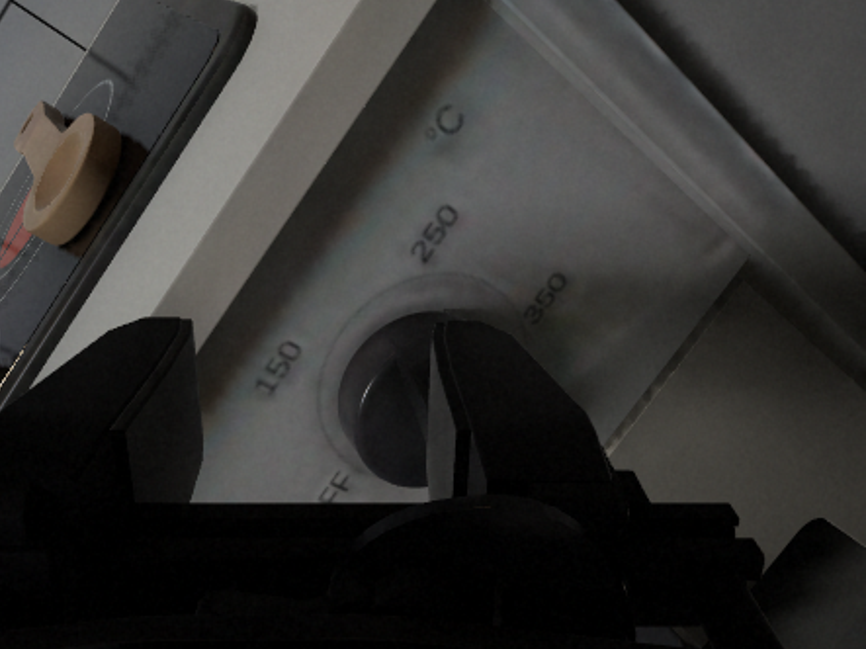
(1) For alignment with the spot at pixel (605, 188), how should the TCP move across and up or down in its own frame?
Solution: Right: 0.062 m / up: 0.013 m.
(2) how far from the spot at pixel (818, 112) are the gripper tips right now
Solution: Roughly 0.151 m.
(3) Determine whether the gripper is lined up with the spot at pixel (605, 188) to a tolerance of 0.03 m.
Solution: Nope.
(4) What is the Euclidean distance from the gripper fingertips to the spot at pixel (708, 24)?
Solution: Roughly 0.122 m.
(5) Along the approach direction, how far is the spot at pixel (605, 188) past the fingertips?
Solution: Roughly 0.070 m.
